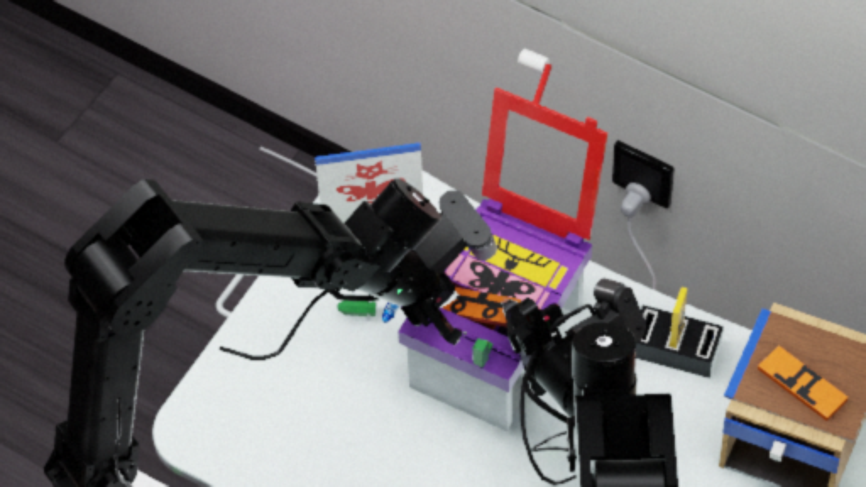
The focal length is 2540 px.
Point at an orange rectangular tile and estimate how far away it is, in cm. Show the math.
Location: (802, 386)
Endpoints: (767, 356), (838, 410)
Apparent size = sqrt((838 - 767)**2 + (410 - 356)**2) = 89 px
Real size ~ 9.3 cm
Distance = focal length * real size / apparent size = 2540 * 9.3 / 89 = 265.4 cm
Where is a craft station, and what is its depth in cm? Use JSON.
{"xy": [533, 218], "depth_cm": 273.9}
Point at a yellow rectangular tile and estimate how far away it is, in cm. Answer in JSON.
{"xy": [516, 264], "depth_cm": 272.2}
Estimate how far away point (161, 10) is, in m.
3.742
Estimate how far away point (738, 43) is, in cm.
301.6
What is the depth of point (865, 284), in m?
3.233
